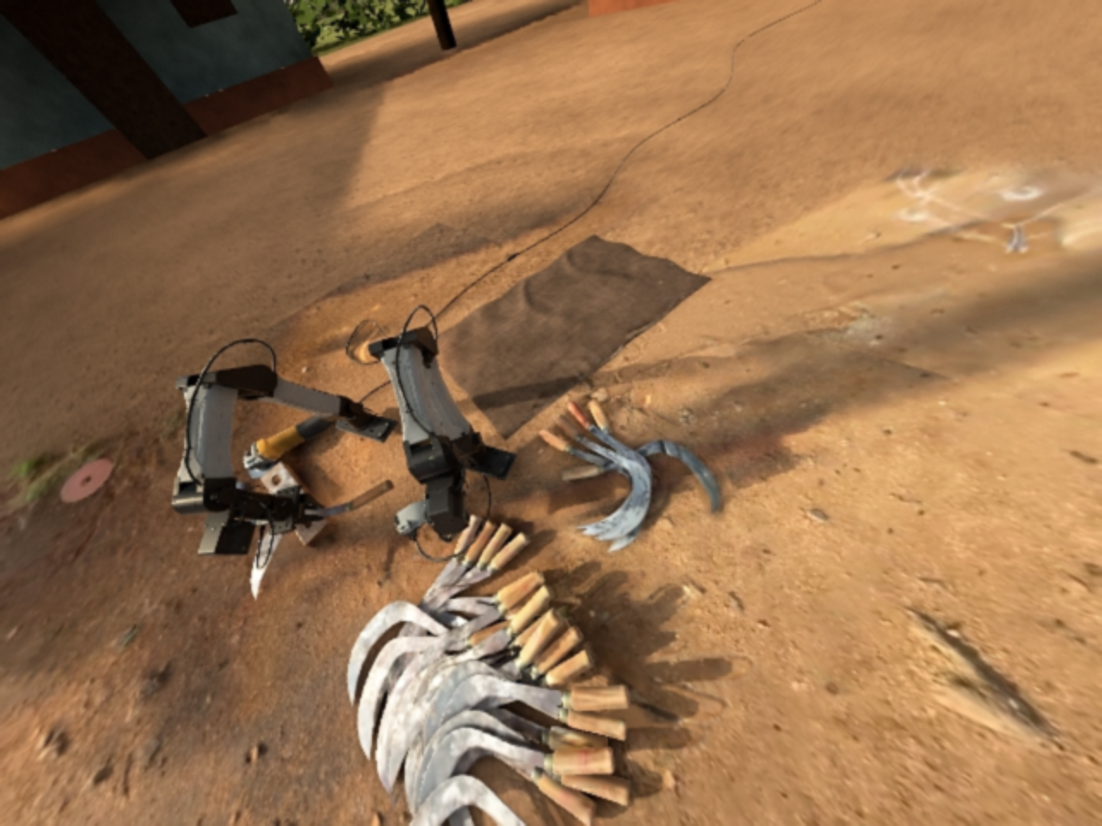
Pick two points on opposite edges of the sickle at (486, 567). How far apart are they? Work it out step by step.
Actual size ≈ 28.1 cm
Endpoints: (426, 612), (527, 538)
Size in pixels = √((527 - 426)² + (612 - 538)²) = 125 px
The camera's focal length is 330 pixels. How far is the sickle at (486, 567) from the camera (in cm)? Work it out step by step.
Depth = focal length × actual size / size in pixels = 330 × 28.1 / 125 = 74.2 cm
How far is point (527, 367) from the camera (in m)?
1.140
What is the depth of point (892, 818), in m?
0.485
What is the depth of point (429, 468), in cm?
57.5
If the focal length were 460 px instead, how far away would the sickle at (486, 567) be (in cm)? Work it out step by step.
Depth = focal length × actual size / size in pixels = 460 × 28.1 / 125 = 103.4 cm
